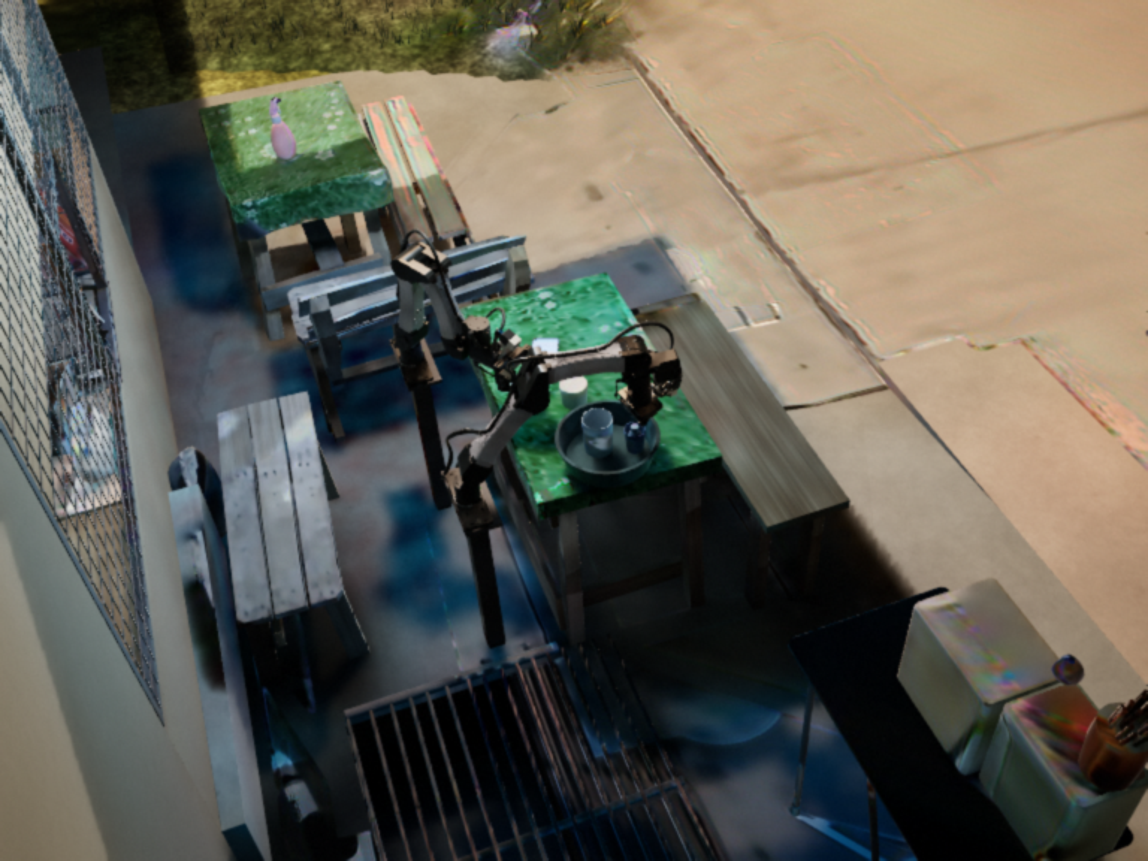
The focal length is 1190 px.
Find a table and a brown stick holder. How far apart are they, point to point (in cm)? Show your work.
Table: at (326, 121), depth ≈ 423.9 cm
Brown stick holder: at (1115, 758), depth ≈ 210.7 cm
Gap across the image ≈ 249.2 cm
Depth gap = 423.9 − 210.7 = 213.2 cm
Distance = √(gap across the image² + depth gap²) = √(249.2² + 213.2²) = 328.0 cm
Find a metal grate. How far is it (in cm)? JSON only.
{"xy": [431, 686], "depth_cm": 323.1}
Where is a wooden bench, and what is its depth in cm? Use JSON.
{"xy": [347, 296], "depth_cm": 347.2}
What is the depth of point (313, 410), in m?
4.08
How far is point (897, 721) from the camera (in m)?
2.63
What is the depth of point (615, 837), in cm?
293.5
